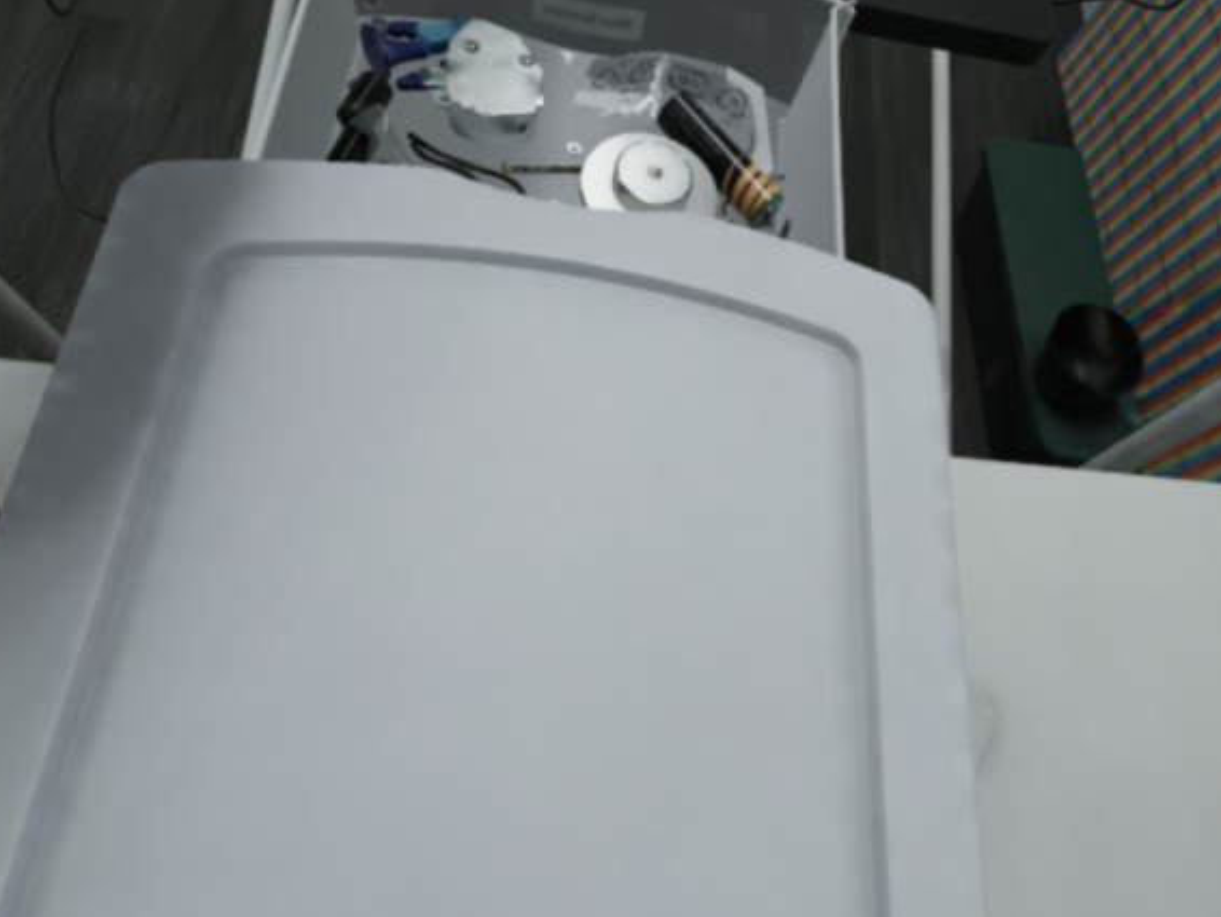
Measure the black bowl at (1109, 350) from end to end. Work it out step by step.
True size ≈ 14.4 cm
Endpoints: (1047, 336), (1138, 382)
Size in pixels = √((1138 - 1047)² + (382 - 336)²) = 102 px
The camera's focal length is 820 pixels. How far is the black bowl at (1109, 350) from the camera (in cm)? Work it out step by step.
Distance from the camera = focal length · true size / size in pixels = 820 · 14.4 / 102 = 115.8 cm
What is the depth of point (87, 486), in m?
0.145
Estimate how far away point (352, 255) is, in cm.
17.4
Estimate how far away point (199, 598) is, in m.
0.144
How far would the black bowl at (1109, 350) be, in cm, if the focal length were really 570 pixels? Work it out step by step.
Distance from the camera = focal length · true size / size in pixels = 570 · 14.4 / 102 = 80.5 cm
